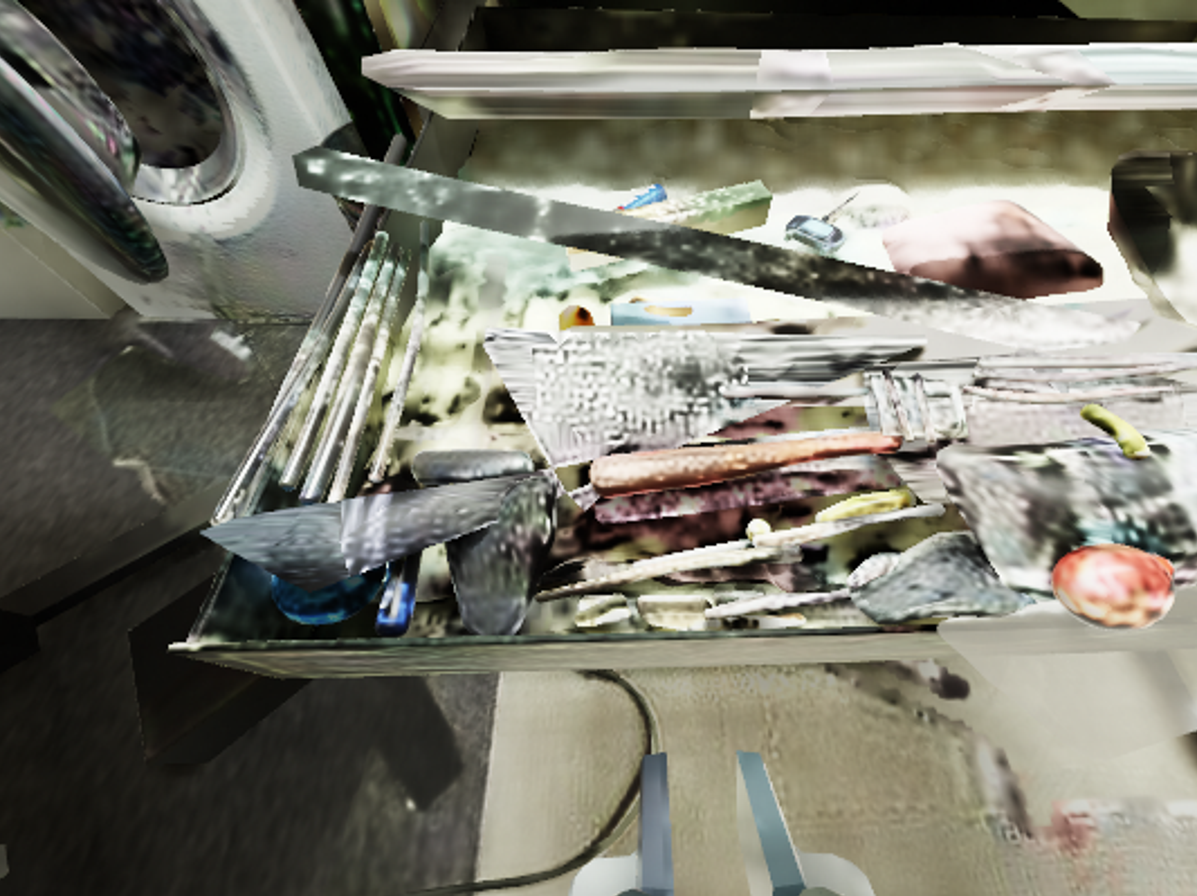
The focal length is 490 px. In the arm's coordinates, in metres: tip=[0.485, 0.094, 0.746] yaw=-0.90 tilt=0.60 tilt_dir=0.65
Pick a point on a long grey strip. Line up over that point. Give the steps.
Long grey strip: at (1007, 360)
Spot straight below the gripper: (651, 752)
Gap right in the picture ≈ 0.116 m
Gap up in the picture ≈ 0.129 m
Picture right, in the arm's axes = (cos(yaw), sin(yaw)) = (cos(-0.90), sin(-0.90)) = (0.622, -0.783)
Picture up, in the arm's axes = (-sin(yaw), cos(yaw)) = (0.783, 0.622)
Move = gap right × picture right + gap up × picture up = 0.116 × (0.622, -0.783) + 0.129 × (0.783, 0.622) = (0.173, -0.011) m
New position = tip + move = (0.485, 0.094) + (0.173, -0.011) = (0.658, 0.083) m
Distance to move = √(0.173² + (-0.011)²) = 0.173 m
Lined up before the move (within 0.02 m)? 0.173 ≥ 0.02, so no
